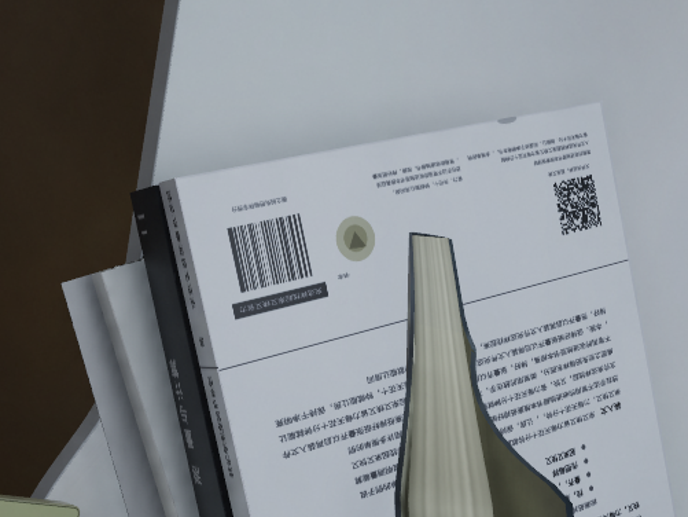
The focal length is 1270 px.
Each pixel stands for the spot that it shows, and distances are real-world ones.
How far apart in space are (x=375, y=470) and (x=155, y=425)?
0.260 feet

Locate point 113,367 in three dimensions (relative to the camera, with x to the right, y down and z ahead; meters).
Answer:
(-0.082, 0.039, 0.455)

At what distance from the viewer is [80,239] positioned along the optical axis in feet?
3.88

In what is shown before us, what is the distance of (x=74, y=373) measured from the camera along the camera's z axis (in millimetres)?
1172

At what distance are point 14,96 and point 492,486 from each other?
1.05 meters

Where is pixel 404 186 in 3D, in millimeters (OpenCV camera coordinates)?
(22, -26, 459)

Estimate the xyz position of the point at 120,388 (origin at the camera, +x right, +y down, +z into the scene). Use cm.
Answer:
(-8.0, 4.7, 45.6)

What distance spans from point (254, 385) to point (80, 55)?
82.5 cm

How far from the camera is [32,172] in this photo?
1162 mm

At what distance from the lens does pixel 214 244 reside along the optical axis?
0.42 m

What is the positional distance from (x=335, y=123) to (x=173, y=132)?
0.07 meters

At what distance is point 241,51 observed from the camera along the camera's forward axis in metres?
0.49

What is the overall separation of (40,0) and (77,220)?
199 mm

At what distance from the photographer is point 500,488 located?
168 millimetres

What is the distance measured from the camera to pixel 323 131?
19.79 inches

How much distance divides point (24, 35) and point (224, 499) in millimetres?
821

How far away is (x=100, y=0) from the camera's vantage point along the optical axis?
3.945 ft

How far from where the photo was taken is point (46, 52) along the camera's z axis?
3.852ft

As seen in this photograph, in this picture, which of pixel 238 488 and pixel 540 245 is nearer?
pixel 238 488
